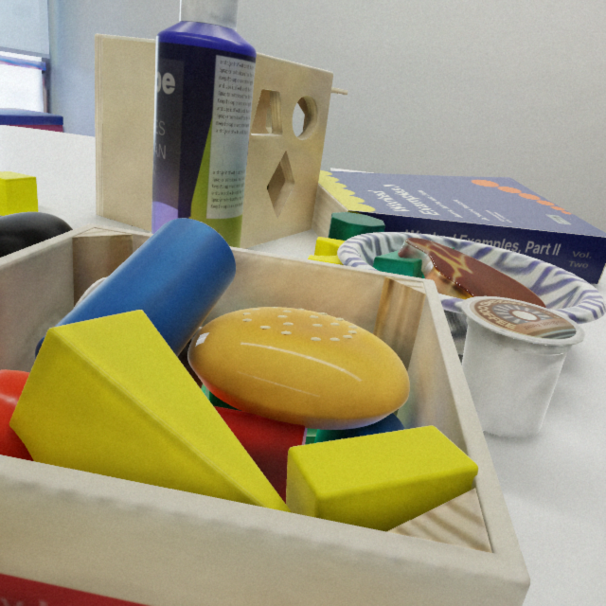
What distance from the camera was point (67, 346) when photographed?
89mm

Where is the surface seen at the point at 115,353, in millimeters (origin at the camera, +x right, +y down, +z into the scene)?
(-34, 9, 94)

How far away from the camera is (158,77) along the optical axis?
0.255 meters

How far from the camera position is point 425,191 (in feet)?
1.671

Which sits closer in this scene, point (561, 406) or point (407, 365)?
point (407, 365)

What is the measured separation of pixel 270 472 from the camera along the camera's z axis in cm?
12.5

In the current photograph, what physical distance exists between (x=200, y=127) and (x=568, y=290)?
22.8cm

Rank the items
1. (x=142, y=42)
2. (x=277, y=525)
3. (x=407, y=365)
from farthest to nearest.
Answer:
(x=142, y=42)
(x=407, y=365)
(x=277, y=525)

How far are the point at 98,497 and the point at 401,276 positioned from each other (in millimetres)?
136

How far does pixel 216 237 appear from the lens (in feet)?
0.537

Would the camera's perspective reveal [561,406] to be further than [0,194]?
No

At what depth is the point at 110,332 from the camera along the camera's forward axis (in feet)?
0.324

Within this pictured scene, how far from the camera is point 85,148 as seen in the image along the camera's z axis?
82.4 cm

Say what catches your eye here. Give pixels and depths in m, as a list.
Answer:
- small white cup (522, 365): 0.199 m
- orange toy (268, 372): 0.131 m
- spray bottle (208, 166): 0.261 m

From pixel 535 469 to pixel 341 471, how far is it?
0.474ft

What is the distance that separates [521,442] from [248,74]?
0.210 metres

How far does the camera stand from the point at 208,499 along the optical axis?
0.074m

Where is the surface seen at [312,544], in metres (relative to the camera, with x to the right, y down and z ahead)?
(0.001, 0.032, 0.070)
